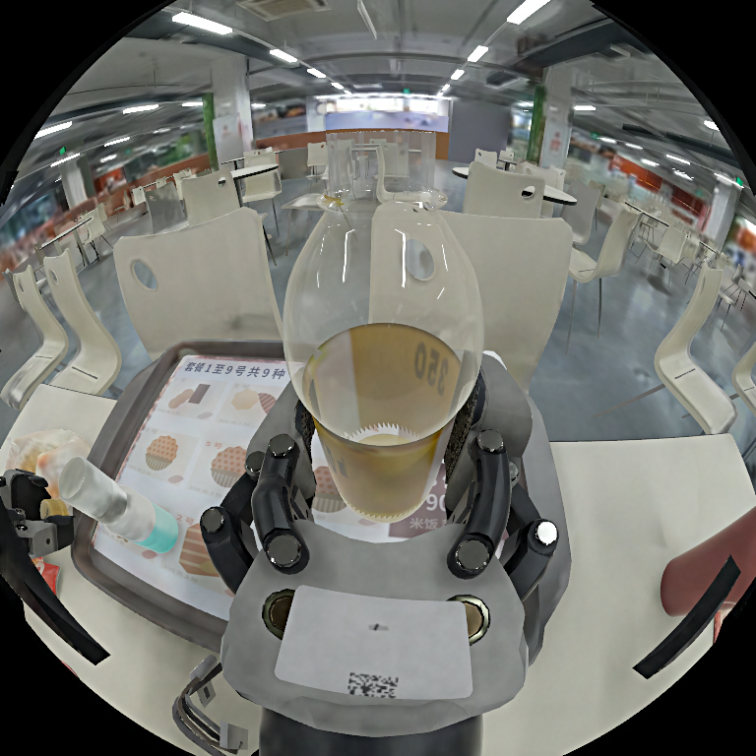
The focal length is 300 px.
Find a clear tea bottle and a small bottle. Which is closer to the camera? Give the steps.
Clear tea bottle: at (353, 285), depth ≈ 5.7 cm
Small bottle: at (146, 517), depth ≈ 14.5 cm
Comparison: 5.7 < 14.5
Closer: clear tea bottle
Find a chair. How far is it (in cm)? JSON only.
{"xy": [711, 407], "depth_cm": 62.8}
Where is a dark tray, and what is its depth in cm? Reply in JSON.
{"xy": [109, 446], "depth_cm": 20.9}
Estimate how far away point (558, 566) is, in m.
0.153
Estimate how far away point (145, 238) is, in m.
0.384
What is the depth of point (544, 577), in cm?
15.0
